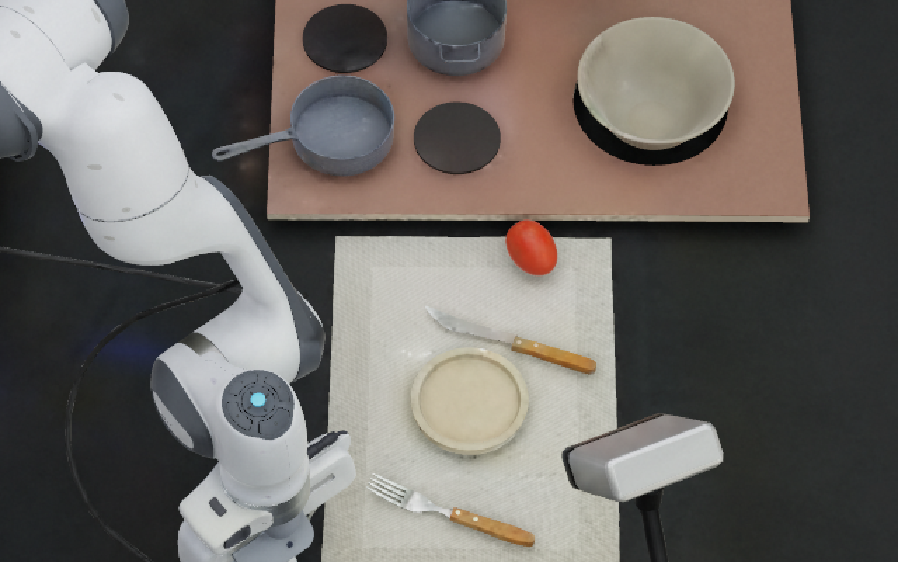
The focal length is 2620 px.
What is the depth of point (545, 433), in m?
2.84
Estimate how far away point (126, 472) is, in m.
2.81
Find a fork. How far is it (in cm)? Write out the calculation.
Position in the image: (416, 500)
Opposite edges: (369, 484), (533, 545)
Apparent size = sqrt((533 - 369)**2 + (545 - 484)**2) = 175 px
Actual size ~ 18.7 cm
Distance from the camera = focal length * actual size / apparent size = 2620 * 18.7 / 175 = 280.0 cm
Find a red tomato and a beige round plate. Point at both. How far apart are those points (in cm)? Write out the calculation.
Red tomato: pixel (538, 246), depth ~ 291.0 cm
Beige round plate: pixel (480, 403), depth ~ 284.8 cm
Difference across the image ~ 18.3 cm
Depth difference = 291.0 - 284.8 = 6.2 cm
Straight-line distance = sqrt(difference across the image**2 + depth difference**2) = sqrt(18.3**2 + 6.2**2) = 19.3 cm
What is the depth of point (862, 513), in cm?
279.4
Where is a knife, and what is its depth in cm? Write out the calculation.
Position in the image: (564, 360)
Opposite edges: (430, 315), (596, 369)
Apparent size = sqrt((596 - 430)**2 + (369 - 315)**2) = 175 px
Actual size ~ 19.5 cm
Distance from the camera = focal length * actual size / apparent size = 2620 * 19.5 / 175 = 291.9 cm
